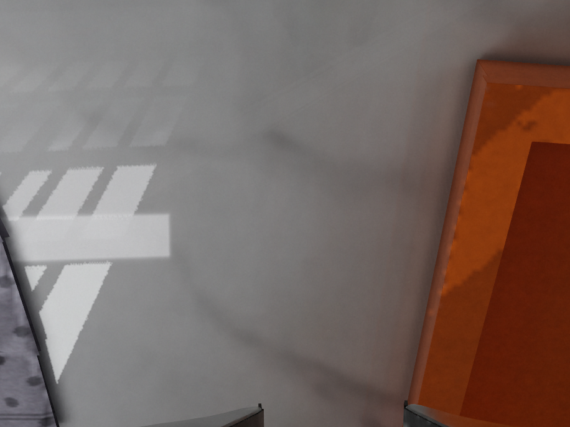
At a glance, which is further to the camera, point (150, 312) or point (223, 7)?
point (150, 312)

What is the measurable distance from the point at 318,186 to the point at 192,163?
0.066 meters

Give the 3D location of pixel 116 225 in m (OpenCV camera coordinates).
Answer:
(-0.092, 0.007, 0.369)

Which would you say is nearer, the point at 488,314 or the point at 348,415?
the point at 488,314

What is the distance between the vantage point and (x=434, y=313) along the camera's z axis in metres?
0.303

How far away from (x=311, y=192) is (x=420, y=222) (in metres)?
0.062

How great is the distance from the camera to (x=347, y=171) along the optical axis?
346mm

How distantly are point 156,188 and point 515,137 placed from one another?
0.187 meters

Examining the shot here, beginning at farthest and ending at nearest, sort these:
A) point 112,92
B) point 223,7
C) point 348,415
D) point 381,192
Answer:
point 348,415 → point 381,192 → point 112,92 → point 223,7

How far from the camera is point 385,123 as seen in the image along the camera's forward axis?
1.086 ft

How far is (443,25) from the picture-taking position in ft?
1.000

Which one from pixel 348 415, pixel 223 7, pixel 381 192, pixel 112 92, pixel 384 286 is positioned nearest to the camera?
pixel 223 7

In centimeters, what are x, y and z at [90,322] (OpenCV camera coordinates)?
(-11.6, 6.5, 40.6)

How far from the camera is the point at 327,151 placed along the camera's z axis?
34.0cm

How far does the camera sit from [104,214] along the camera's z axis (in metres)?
0.366

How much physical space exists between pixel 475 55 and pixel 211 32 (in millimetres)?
123

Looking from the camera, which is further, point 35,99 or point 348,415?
point 348,415

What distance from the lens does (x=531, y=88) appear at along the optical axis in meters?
0.242

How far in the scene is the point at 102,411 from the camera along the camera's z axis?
44.5 cm

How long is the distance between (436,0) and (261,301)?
0.193m

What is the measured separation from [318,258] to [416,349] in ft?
0.298

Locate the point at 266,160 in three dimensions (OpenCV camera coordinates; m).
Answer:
(-0.010, -0.027, 0.344)

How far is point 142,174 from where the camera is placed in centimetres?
35.2
